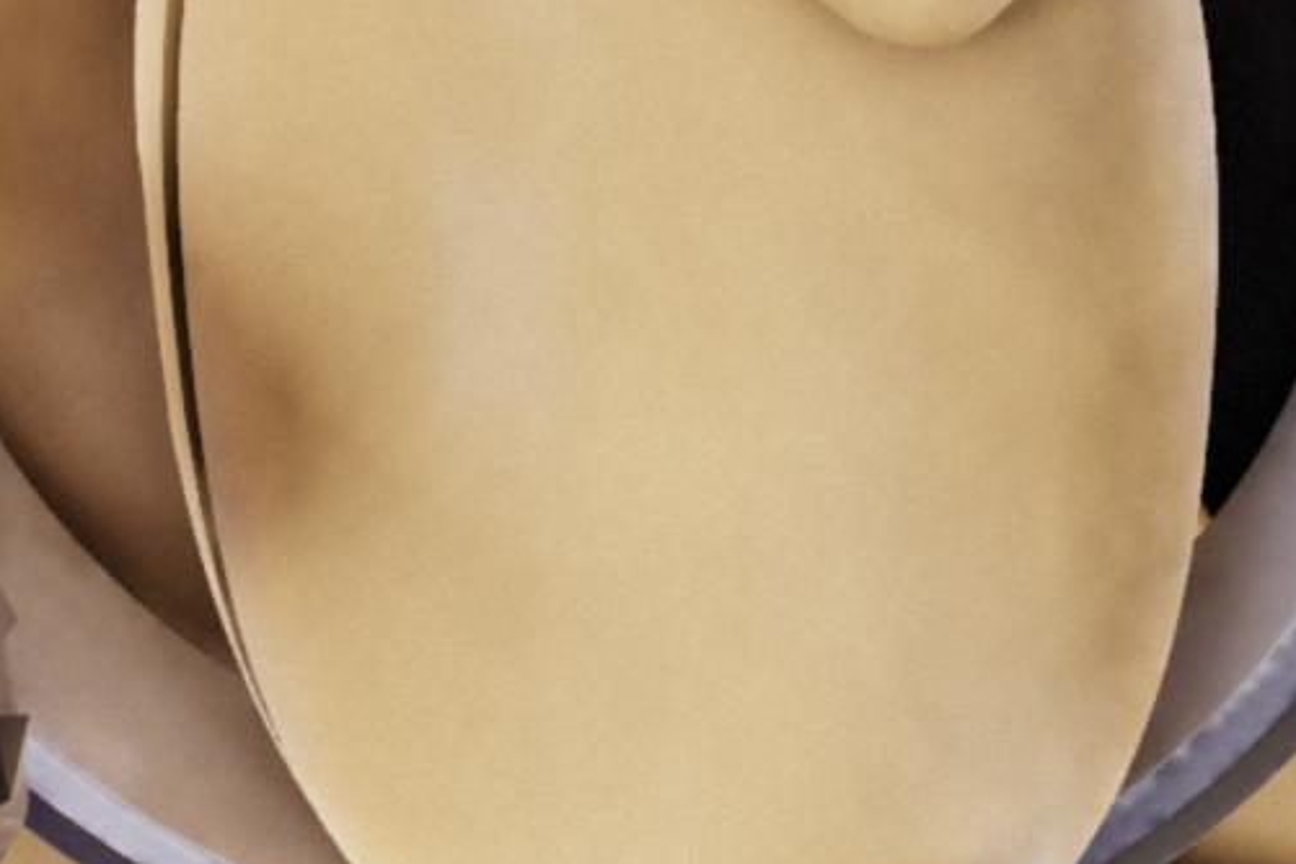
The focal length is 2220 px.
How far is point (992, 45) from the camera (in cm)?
6.8
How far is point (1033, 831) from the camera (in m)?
0.080
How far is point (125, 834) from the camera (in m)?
0.104
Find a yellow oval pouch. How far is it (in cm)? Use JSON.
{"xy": [565, 316], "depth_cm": 6.8}
